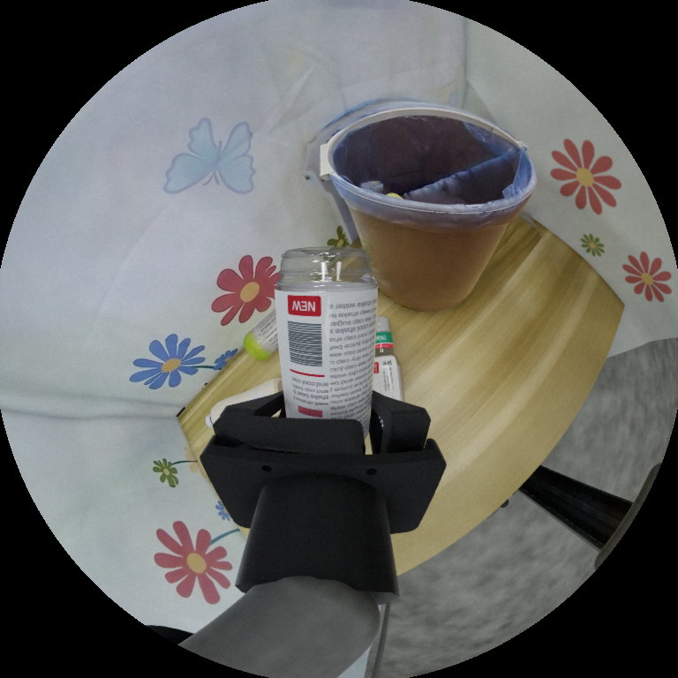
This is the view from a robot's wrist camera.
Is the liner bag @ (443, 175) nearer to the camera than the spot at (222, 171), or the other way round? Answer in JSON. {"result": "spot at (222, 171)"}
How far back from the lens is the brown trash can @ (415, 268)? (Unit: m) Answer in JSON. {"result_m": 0.281}
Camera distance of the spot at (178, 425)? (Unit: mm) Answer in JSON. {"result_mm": 502}
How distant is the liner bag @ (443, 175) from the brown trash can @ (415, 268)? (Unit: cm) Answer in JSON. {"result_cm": 22.3}
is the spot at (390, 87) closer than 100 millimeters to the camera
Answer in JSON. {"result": false}
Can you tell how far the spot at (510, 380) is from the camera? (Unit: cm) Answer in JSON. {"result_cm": 34.5}
